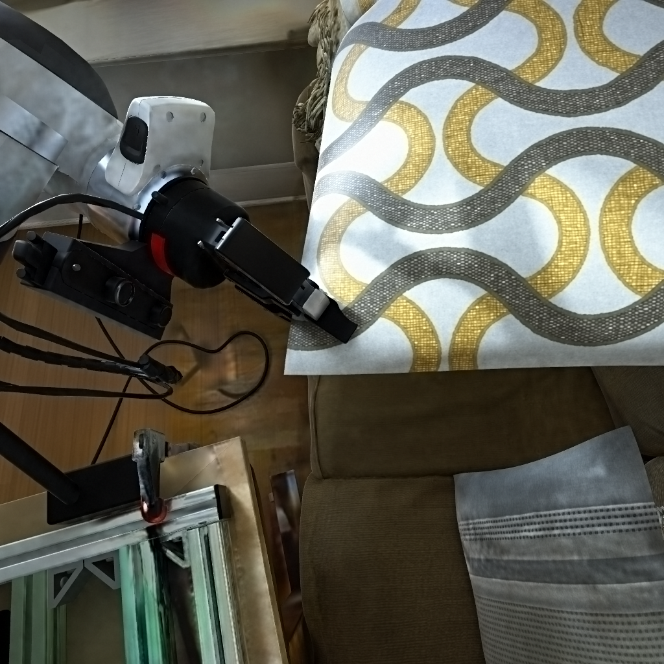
Prompt: Tell me the distance from the camera to the spot at (324, 202).
Response: 33.7 cm.

Prompt: Tell me the distance from the camera to the spot at (251, 255).
Response: 27.2 cm.

Prompt: Tell me the distance from the camera to the spot at (47, 639).
Response: 44.3 cm.

